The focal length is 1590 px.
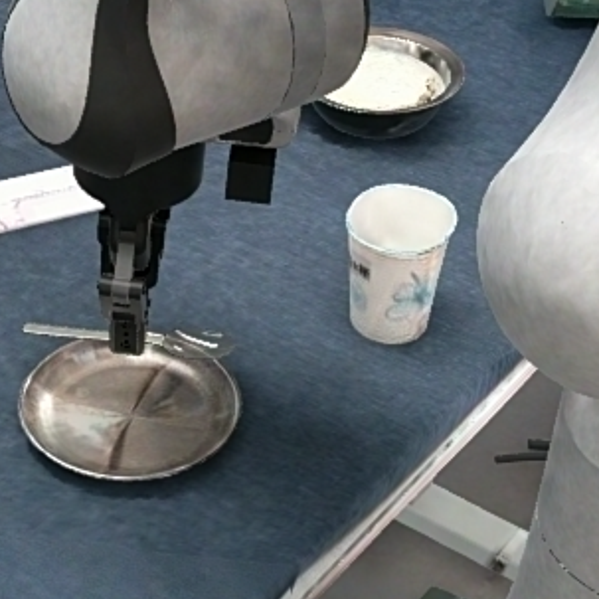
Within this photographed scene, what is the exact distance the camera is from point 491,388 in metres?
1.074

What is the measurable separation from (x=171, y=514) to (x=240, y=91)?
0.307m

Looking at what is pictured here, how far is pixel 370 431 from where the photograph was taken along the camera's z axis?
39.33 inches

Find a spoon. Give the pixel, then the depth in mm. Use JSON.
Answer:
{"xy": [180, 341], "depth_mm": 997}

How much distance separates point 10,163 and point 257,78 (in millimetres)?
522

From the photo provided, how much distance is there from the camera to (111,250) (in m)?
0.897

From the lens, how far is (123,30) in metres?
0.666

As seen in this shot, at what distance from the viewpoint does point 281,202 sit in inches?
46.84

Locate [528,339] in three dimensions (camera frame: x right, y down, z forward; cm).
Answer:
(8.0, 1.4, 55.7)

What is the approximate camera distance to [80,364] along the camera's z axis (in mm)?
1026

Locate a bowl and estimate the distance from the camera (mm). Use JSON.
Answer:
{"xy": [364, 127], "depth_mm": 1242}

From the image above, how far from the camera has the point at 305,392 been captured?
3.361 ft

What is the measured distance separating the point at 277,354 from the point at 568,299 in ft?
1.741

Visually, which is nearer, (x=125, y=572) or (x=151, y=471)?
(x=125, y=572)

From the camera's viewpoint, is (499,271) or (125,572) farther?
(125,572)

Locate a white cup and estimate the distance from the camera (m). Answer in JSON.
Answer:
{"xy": [402, 228], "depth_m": 1.081}

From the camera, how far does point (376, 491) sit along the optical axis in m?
0.967

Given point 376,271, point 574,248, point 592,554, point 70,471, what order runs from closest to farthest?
point 574,248 → point 592,554 → point 70,471 → point 376,271

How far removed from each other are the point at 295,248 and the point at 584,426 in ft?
1.633

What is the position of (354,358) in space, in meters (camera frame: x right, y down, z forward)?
(0.037, 0.039, 1.054)
